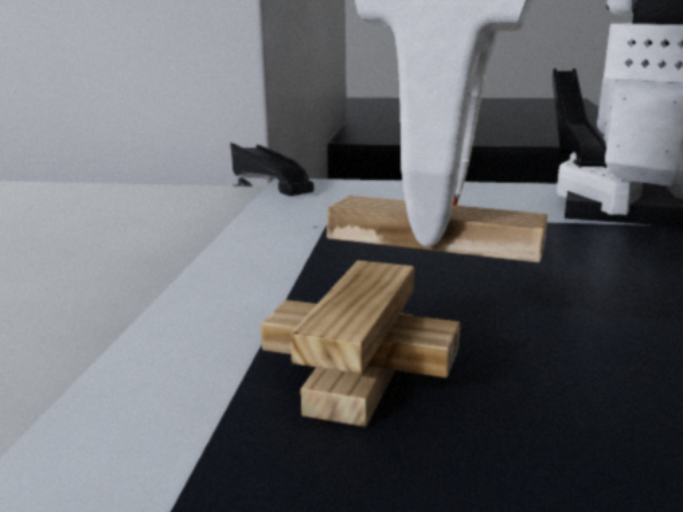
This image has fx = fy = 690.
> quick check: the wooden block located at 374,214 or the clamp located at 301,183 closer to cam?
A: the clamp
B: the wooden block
B: the wooden block
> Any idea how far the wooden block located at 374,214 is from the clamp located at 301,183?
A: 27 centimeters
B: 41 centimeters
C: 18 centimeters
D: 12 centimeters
A: 27 centimeters
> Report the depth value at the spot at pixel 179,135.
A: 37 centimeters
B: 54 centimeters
B: 54 centimeters
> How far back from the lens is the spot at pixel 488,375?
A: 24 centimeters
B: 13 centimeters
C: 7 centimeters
A: 24 centimeters
